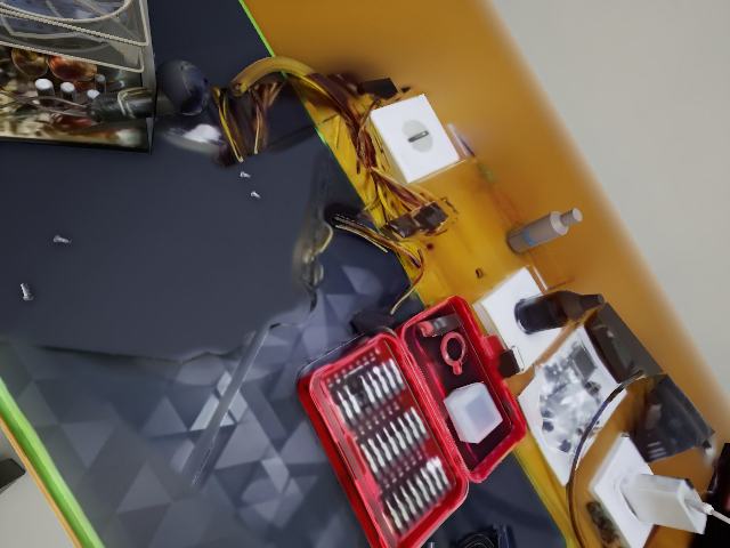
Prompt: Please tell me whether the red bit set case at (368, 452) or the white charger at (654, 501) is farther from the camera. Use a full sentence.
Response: In terms of distance to the camera, between the red bit set case at (368, 452) and the white charger at (654, 501) the larger belongs to the white charger.

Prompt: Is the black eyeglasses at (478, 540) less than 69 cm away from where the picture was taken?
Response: yes

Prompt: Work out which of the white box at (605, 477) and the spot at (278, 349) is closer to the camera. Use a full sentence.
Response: Between the white box at (605, 477) and the spot at (278, 349), the one that comes first in depth is the spot at (278, 349).

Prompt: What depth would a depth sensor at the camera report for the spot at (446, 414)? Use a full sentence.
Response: The estimated depth of the spot at (446, 414) from the camera is 40.4 cm.

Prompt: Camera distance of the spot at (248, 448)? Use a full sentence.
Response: The picture puts the spot at (248, 448) at a depth of 31.2 cm.

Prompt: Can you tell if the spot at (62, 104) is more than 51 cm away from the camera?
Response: no

